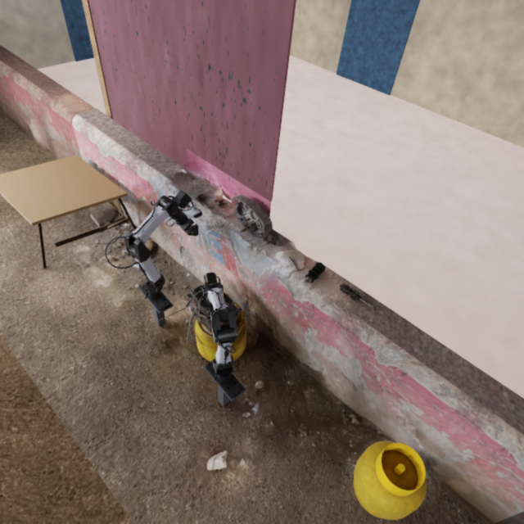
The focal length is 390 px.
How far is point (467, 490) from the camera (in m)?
1.645
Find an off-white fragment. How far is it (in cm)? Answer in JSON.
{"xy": [219, 460], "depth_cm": 172.0}
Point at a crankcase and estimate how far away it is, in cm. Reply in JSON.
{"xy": [260, 224], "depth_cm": 189.7}
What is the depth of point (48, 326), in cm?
216.7
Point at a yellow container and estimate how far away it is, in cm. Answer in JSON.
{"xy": [399, 490], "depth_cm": 145.7}
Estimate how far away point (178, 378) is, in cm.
200.9
